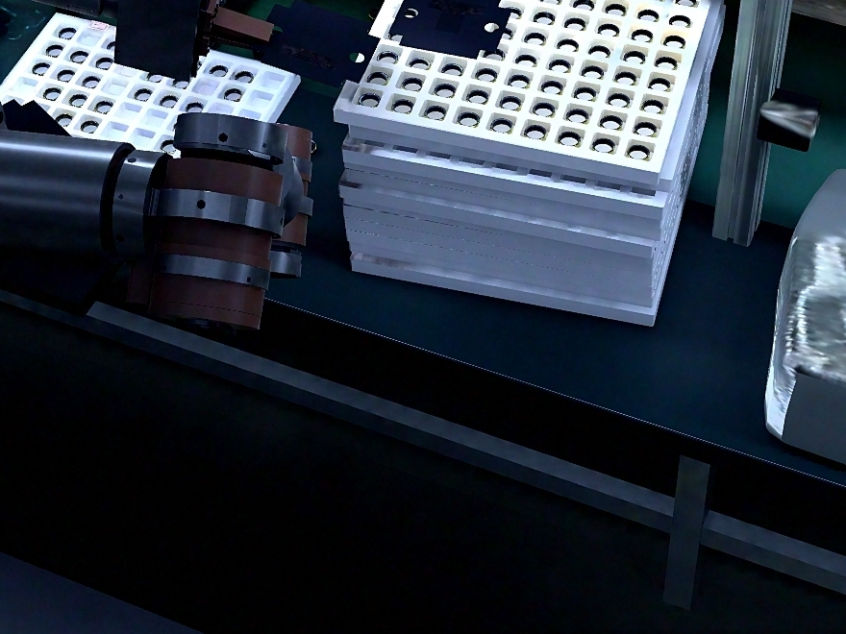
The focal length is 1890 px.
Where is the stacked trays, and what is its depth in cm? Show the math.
Pixel: (642, 251)
Opposite edges: (338, 182), (652, 253)
Apparent size = sqrt((652 - 338)^2 + (253 - 182)^2) = 322 px
Physical size: about 33.9 cm
Distance from the camera = focal length * physical size / apparent size = 1890 * 33.9 / 322 = 199.0 cm
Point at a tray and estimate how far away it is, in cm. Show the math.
Pixel: (587, 100)
Opposite edges: (378, 14), (690, 76)
Apparent size = sqrt((690 - 378)^2 + (76 - 14)^2) = 318 px
Physical size: about 34.0 cm
Distance from the camera = focal length * physical size / apparent size = 1890 * 34.0 / 318 = 202.1 cm
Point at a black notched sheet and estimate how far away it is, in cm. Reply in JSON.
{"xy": [315, 29], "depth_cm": 197.1}
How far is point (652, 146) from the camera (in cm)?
189.8
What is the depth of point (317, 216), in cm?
216.5
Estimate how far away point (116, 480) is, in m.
2.870
